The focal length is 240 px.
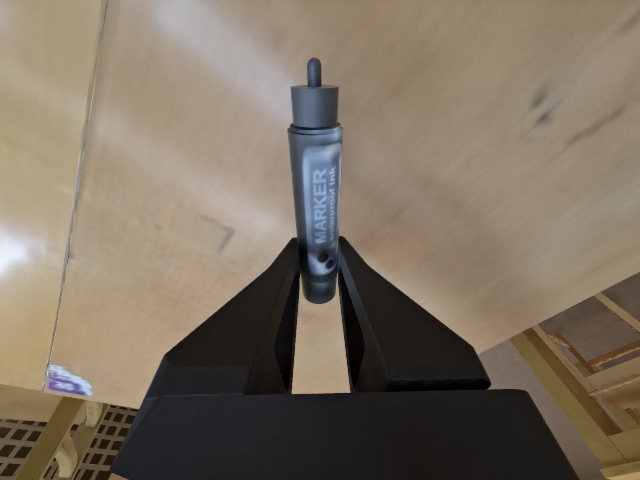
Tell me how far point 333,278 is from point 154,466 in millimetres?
89

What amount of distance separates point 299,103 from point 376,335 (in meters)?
0.068

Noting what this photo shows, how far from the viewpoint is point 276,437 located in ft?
0.125

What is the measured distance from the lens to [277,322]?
0.217ft

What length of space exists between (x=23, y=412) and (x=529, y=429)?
168.5 centimetres

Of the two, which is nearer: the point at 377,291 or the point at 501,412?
the point at 501,412

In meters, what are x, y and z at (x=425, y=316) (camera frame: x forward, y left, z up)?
(0.057, -0.025, -0.018)

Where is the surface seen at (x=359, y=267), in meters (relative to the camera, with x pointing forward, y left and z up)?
(0.082, -0.014, -0.010)

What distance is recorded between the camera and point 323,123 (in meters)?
0.075

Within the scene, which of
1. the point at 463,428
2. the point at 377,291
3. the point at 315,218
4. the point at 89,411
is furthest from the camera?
the point at 89,411

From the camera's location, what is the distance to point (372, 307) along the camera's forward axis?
0.061 m

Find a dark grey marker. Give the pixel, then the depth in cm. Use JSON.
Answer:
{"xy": [319, 225], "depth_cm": 9.5}

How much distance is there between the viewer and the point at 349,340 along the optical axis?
0.315 ft

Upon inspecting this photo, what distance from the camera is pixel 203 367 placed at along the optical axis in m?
0.045

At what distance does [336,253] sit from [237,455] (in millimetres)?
81

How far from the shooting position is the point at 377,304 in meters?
0.062

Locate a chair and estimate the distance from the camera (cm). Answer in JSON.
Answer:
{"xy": [64, 454], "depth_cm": 58.1}

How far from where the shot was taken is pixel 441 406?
1.58 inches

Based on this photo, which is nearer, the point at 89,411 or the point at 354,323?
the point at 354,323
